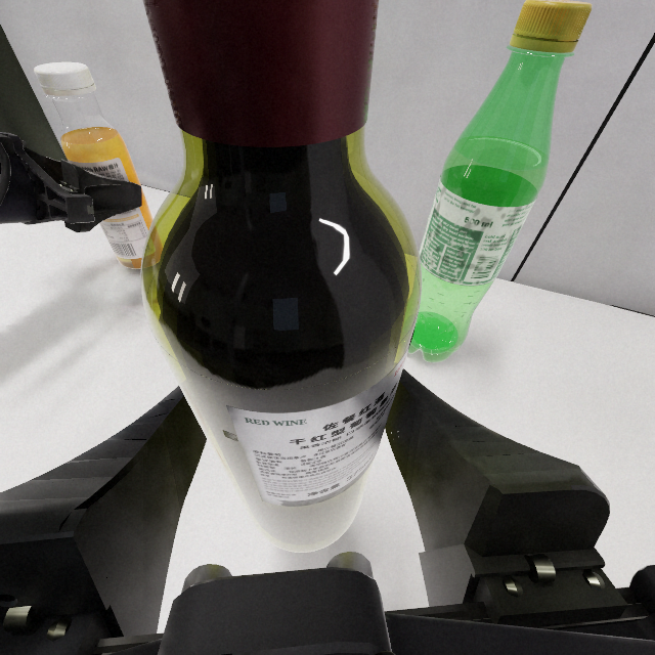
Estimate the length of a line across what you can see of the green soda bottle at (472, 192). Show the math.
True span: about 6.0 cm
Endpoints: (440, 176), (526, 219)
Apparent span = sqrt((526 - 440)^2 + (219 - 176)^2) = 96 px
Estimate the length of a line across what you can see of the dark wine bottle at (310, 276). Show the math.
True span: about 5.0 cm
Endpoints: (140, 276), (421, 276)
Apparent span = 421 - 140 = 281 px
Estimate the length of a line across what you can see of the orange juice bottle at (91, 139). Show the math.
True span: about 4.9 cm
Endpoints: (63, 151), (116, 130)
Apparent span = sqrt((116 - 63)^2 + (151 - 130)^2) = 57 px
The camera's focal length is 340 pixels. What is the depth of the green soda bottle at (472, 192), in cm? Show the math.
Distance from the camera = focal length * true span / apparent span = 340 * 6.0 / 96 = 21.2 cm
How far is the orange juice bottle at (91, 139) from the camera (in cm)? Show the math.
Distance from the camera = focal length * true span / apparent span = 340 * 4.9 / 57 = 29.2 cm
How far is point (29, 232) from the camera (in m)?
0.443
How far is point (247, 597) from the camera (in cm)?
3.0
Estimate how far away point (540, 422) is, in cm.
28.3
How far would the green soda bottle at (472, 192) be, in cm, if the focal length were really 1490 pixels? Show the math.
Distance from the camera = focal length * true span / apparent span = 1490 * 6.0 / 96 = 93.1 cm
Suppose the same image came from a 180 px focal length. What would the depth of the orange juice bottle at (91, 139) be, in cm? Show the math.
Distance from the camera = focal length * true span / apparent span = 180 * 4.9 / 57 = 15.5 cm
